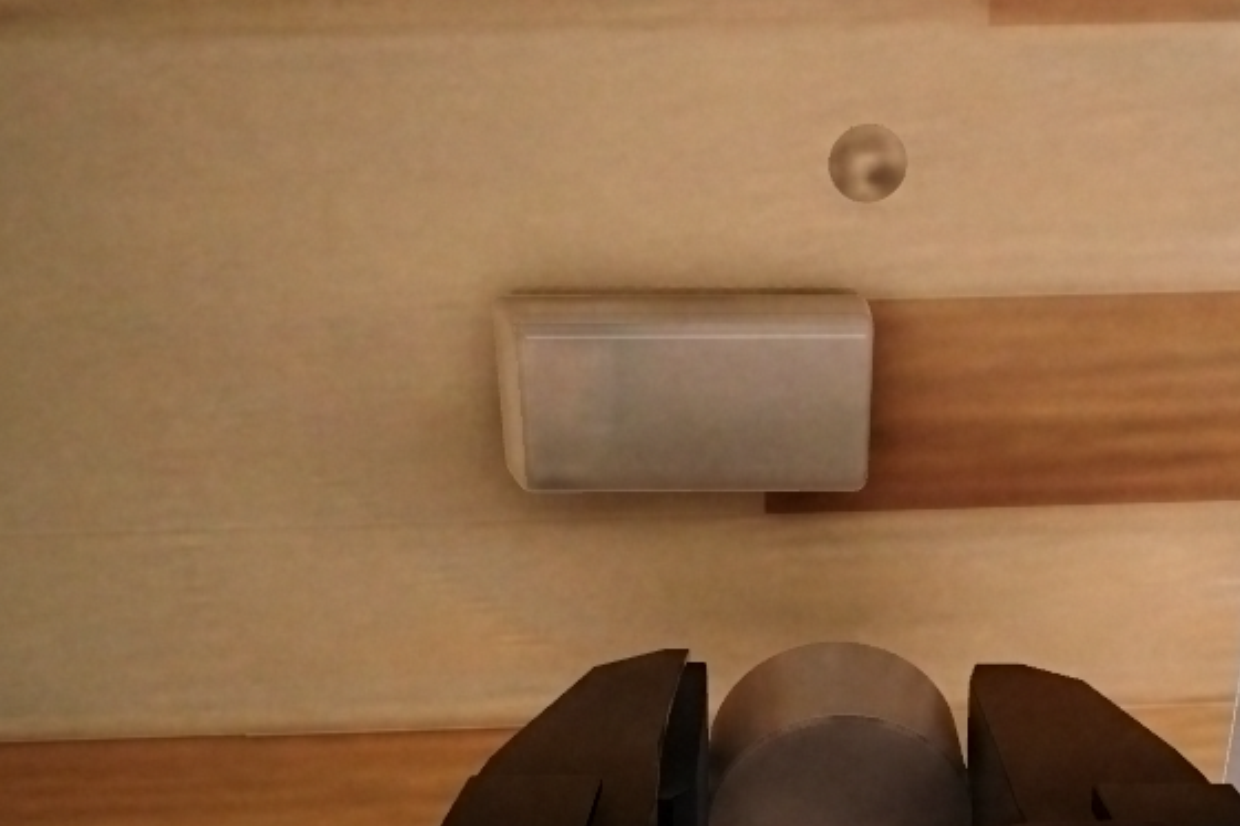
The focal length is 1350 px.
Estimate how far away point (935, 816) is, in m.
0.133
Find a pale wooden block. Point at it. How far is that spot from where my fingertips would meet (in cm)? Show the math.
Where the fingertips would meet: at (836, 741), depth ≈ 14.3 cm
Pale wooden block: at (698, 399), depth ≈ 15.3 cm
Ahead = object depth − fingertip depth = 15.3 − 14.3 = 1.0 cm
Right of the fingertips ≈ -1.5 cm
Down from the fingertips ≈ -3.7 cm
Straight-line distance = √(ahead² + right² + down²) = √(1.0² + (-1.5)² + (-3.7)²) = 4.1 cm
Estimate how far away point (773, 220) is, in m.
0.155
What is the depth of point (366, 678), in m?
0.180
